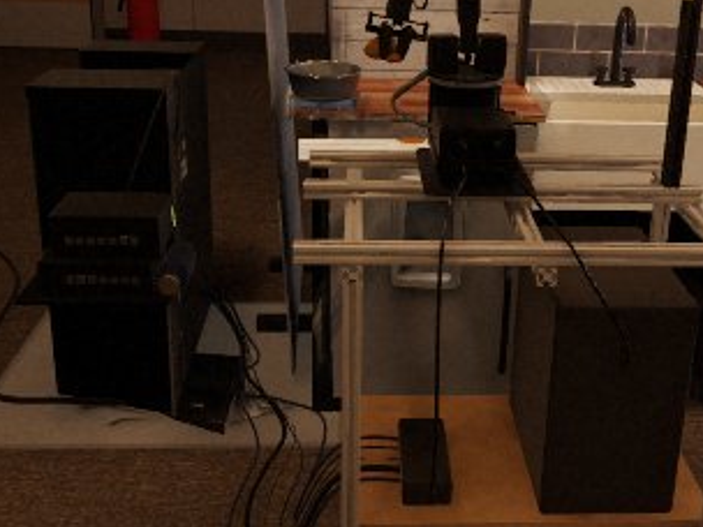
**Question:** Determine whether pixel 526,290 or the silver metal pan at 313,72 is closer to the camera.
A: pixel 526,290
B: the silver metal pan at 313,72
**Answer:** A

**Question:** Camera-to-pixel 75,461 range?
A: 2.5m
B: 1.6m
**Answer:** B

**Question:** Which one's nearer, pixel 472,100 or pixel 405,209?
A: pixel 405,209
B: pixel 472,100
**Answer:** B

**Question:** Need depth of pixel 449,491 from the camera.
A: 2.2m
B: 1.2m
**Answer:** B

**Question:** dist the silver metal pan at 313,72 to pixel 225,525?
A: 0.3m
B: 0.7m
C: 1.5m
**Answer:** B

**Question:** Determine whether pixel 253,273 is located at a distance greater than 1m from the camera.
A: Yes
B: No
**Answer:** A

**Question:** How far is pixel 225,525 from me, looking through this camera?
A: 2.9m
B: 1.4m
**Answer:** B

